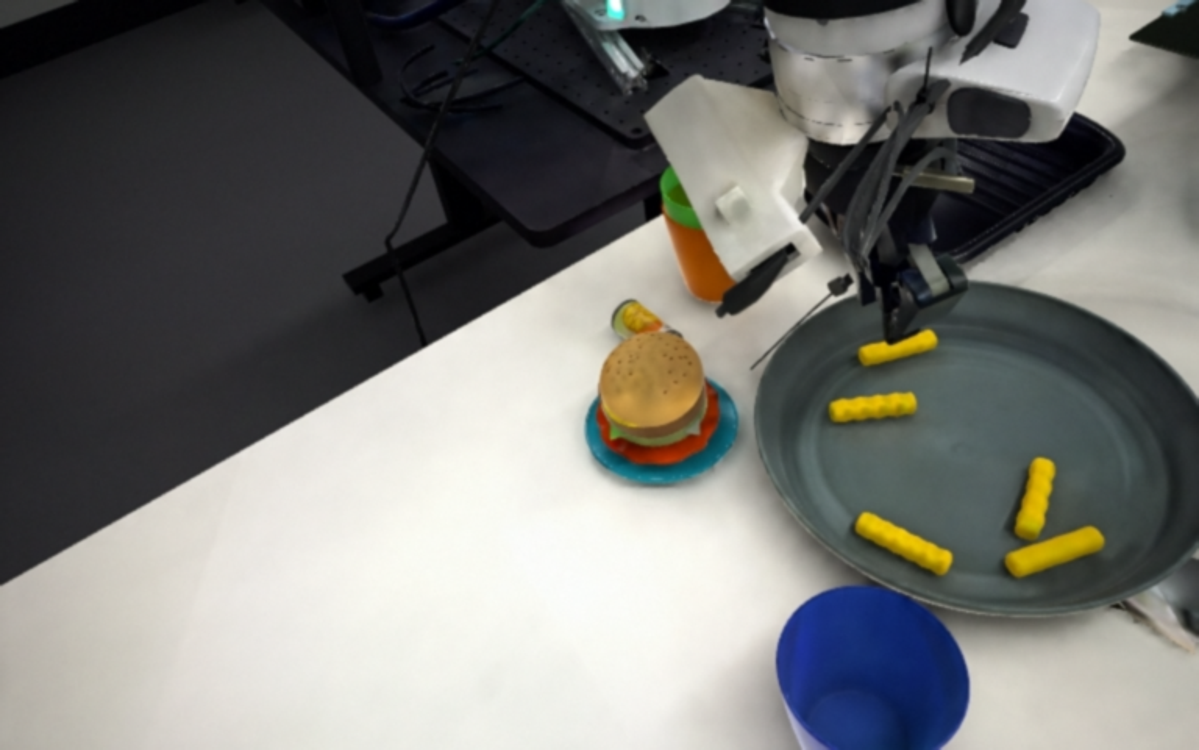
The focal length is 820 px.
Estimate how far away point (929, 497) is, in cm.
48.6
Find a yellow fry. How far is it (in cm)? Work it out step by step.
Position in the image: (868, 358)
Edge pixels: (858, 357), (936, 338)
Apparent size = √((936 - 858)² + (357 - 338)²) = 80 px
Real size ≈ 5.4 cm
Depth = focal length × real size / apparent size = 820 × 5.4 / 80 = 55.4 cm
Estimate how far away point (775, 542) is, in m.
0.486
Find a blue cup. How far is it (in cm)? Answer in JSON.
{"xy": [859, 689], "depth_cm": 41.8}
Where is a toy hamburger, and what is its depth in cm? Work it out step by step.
Position in the image: (640, 396)
Edge pixels: (658, 331), (658, 464)
Apparent size = 464 - 331 = 133 px
Real size ≈ 8.4 cm
Depth = focal length × real size / apparent size = 820 × 8.4 / 133 = 51.8 cm
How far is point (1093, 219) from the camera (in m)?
0.646
